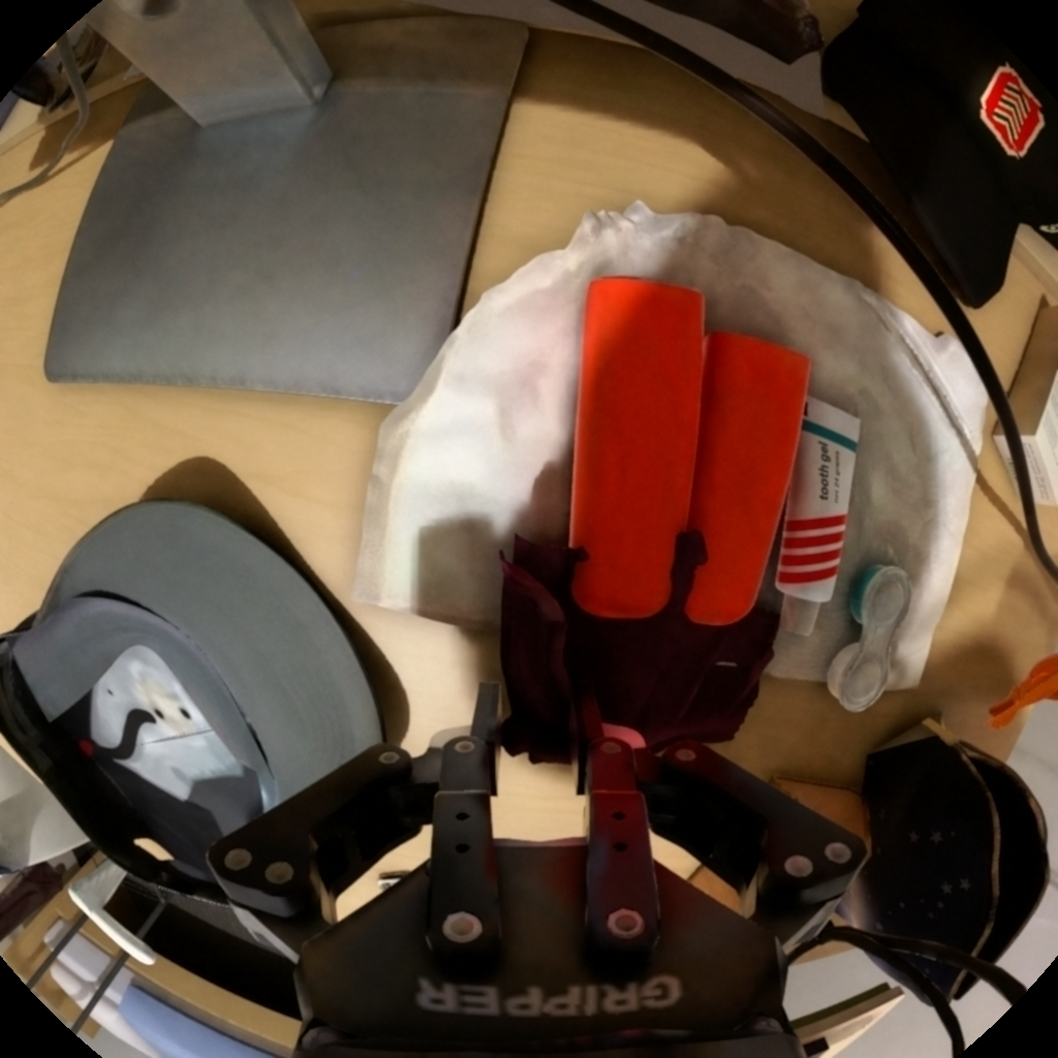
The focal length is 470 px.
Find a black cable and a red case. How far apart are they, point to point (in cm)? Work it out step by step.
Black cable: at (671, 50), depth ~ 7.1 cm
Red case: at (626, 489), depth ~ 14.4 cm
Difference across the image ~ 11.1 cm
Depth difference = 14.4 - 7.1 = 7.3 cm
Straight-line distance = sqrt(difference across the image**2 + depth difference**2) = sqrt(11.1**2 + 7.3**2) = 13.3 cm
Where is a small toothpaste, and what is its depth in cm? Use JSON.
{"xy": [827, 433], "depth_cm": 15.5}
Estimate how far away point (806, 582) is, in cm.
14.8
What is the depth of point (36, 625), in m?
0.124
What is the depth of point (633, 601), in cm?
15.1
